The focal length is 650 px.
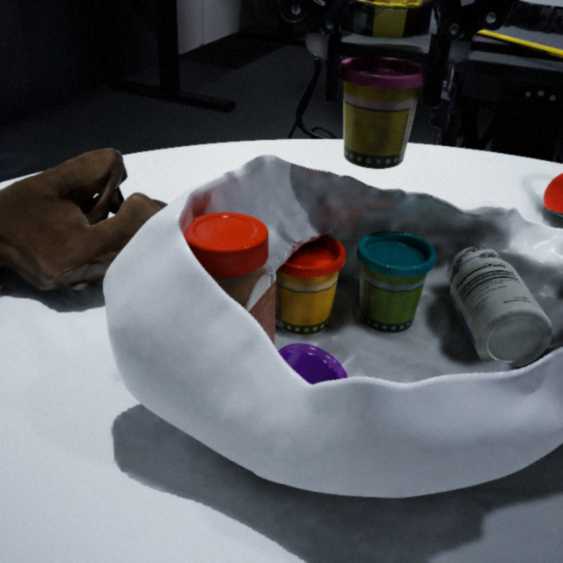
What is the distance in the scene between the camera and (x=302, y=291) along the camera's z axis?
410 millimetres

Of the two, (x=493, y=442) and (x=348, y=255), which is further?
(x=348, y=255)

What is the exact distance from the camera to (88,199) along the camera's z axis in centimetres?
49.0

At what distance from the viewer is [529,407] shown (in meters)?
0.26

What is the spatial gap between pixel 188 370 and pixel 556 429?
0.16 m

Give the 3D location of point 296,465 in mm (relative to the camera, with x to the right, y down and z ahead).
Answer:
(6, 81, 287)

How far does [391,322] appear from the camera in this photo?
16.98 inches

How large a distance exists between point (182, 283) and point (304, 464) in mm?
98

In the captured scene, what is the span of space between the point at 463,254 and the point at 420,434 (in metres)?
0.22

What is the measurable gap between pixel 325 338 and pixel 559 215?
29.3 cm

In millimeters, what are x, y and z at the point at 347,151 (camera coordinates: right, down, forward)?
(40, -78, 395)

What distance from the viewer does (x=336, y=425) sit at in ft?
0.89

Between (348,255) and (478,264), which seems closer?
(478,264)

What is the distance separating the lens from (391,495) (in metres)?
0.27

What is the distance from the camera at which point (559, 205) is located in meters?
0.58

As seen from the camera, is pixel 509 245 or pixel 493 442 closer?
pixel 493 442

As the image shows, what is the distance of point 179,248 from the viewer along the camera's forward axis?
0.31 m

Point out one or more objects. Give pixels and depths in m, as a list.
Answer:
- play dough tub [399, 294]: 0.417 m
- pencil [509, 39]: 0.776 m
